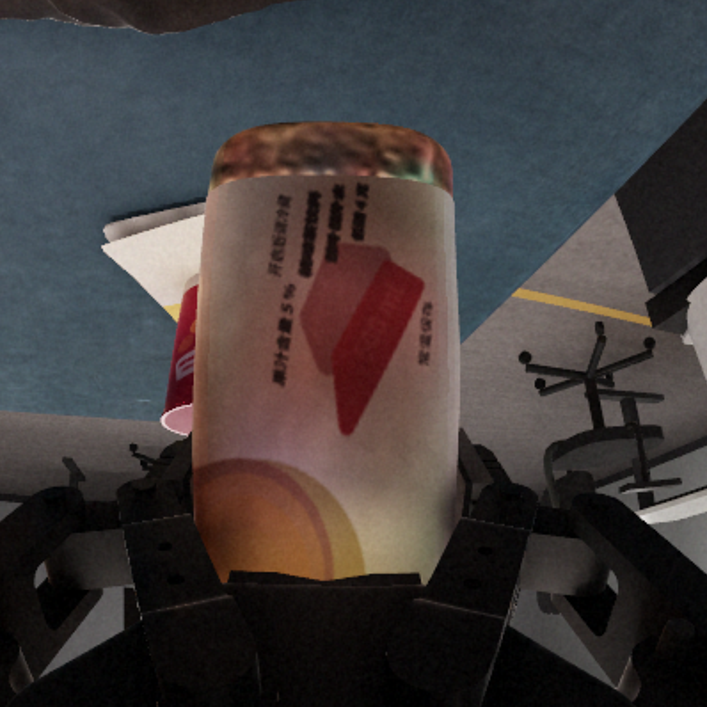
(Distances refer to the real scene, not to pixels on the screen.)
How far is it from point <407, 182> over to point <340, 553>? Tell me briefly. The 3D distance between point <407, 182> and point <340, 553> comes to 77mm.
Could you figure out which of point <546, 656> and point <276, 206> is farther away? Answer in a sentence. Depth comparison of point <546, 656> and point <276, 206>: the farther is point <276, 206>.
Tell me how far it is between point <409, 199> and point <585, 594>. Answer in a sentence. The vector from point <409, 199> to point <585, 594> has a length of 90mm.
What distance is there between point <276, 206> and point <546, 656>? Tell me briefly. The estimated distance from point <546, 656> to point <276, 206> is 95mm.
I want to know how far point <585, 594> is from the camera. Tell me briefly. Point <585, 594> sits 102mm from the camera.
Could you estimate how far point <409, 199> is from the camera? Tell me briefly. Point <409, 199> sits 114mm from the camera.
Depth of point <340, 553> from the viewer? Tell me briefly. Point <340, 553> is at a depth of 105mm.
